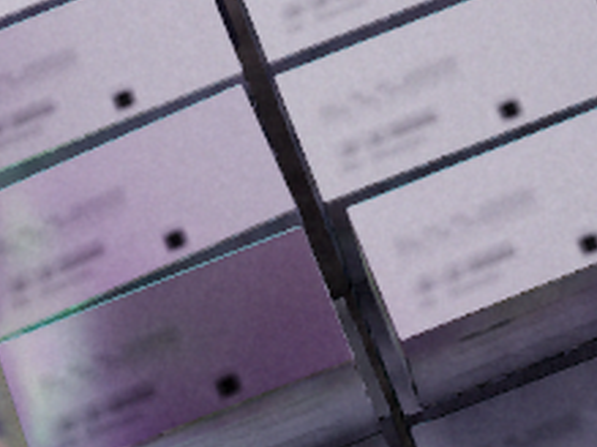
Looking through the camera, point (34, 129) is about 642 mm away.
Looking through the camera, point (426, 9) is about 644 mm away.
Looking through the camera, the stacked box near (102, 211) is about 631 mm away.
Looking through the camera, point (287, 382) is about 607 mm away.
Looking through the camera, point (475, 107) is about 626 mm away.
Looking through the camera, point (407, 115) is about 628 mm away.
